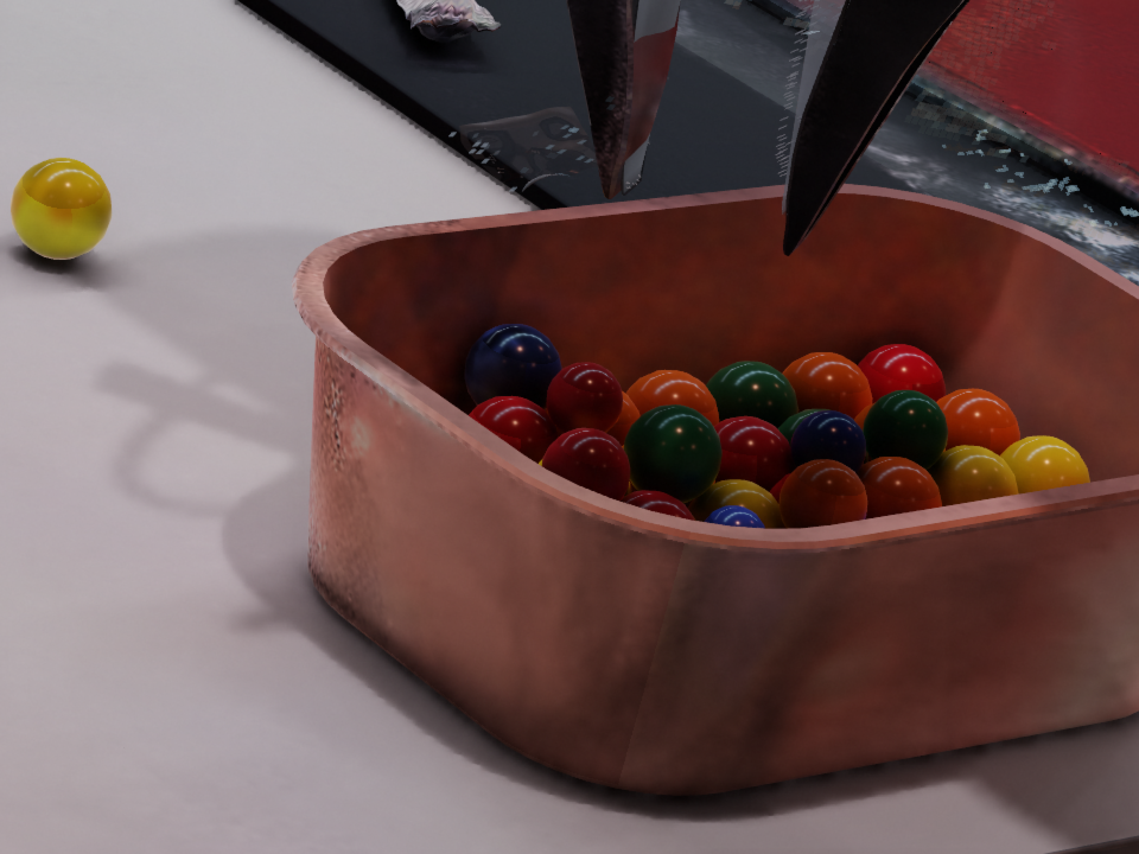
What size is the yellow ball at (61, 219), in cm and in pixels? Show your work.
Actual size ≈ 1.8 cm
Edge pixels: (61, 158), (61, 259)
Size in pixels = 259 − 158 = 101 px
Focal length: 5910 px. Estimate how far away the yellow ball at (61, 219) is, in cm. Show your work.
Depth = focal length × actual size ÷ size in pixels = 5910 × 1.8 ÷ 101 = 105.3 cm
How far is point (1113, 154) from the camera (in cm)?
123.7
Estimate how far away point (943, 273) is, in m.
1.067
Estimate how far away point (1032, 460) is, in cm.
102.4
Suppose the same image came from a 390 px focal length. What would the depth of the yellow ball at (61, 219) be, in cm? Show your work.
Depth = focal length × actual size ÷ size in pixels = 390 × 1.8 ÷ 101 = 7.0 cm
